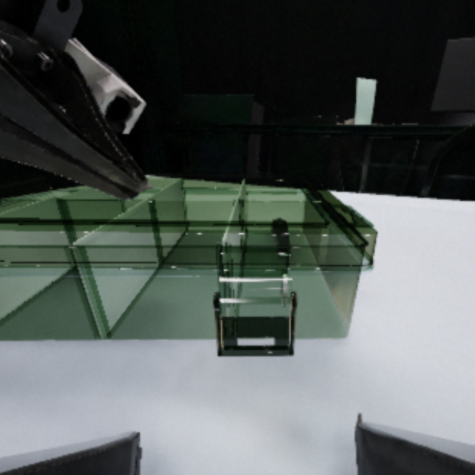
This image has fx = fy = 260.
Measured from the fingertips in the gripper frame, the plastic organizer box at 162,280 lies 3 cm left, 4 cm up and 3 cm forward.
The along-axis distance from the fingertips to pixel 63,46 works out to 5 cm.
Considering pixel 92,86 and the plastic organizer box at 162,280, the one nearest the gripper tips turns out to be the plastic organizer box at 162,280.
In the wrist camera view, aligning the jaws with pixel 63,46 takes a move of 10 cm left and 16 cm up.
